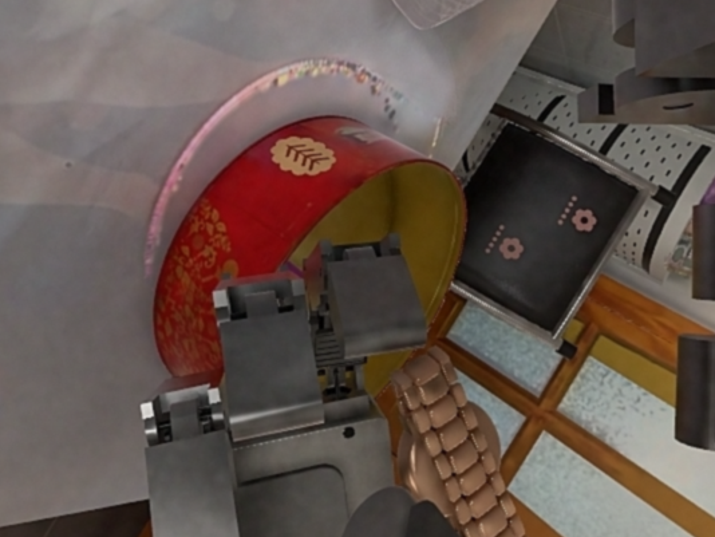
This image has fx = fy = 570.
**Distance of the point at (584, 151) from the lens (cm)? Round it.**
109

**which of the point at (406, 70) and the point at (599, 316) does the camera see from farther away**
point at (599, 316)

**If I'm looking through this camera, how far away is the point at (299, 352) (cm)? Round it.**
15

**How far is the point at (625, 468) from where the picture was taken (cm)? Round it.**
133

